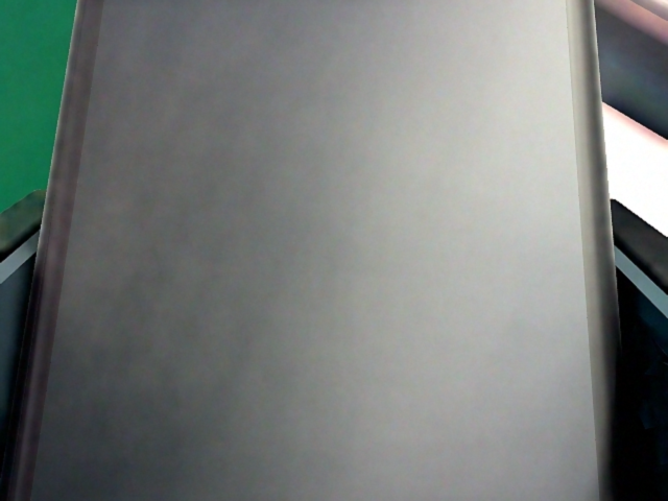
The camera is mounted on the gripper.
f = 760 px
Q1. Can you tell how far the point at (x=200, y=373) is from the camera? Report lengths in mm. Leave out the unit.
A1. 65

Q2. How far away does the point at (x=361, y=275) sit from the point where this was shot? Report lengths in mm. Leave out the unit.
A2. 67

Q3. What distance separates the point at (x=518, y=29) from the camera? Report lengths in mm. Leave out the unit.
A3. 75

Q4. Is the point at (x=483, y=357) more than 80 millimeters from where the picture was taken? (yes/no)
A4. no

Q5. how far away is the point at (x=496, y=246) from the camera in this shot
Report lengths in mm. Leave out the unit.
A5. 68

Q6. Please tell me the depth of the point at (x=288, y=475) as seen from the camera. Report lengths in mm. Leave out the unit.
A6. 62

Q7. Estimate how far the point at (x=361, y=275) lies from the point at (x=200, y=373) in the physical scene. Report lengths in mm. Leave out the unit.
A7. 16

